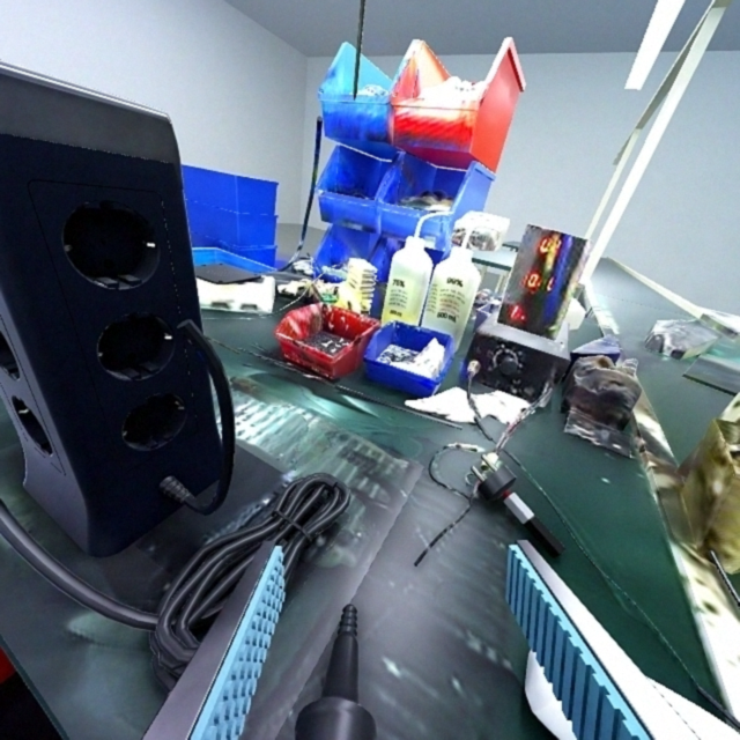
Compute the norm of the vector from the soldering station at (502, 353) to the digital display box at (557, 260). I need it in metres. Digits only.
0.136
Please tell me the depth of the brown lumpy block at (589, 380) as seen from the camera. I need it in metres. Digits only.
0.418
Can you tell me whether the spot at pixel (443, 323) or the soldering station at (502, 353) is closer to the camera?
soldering station at (502, 353)
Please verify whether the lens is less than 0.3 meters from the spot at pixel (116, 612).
Yes
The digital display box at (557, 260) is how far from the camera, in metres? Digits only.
0.400
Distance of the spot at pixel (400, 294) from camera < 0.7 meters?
Yes
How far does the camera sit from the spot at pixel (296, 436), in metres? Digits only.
0.296
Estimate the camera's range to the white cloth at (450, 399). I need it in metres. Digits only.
0.376
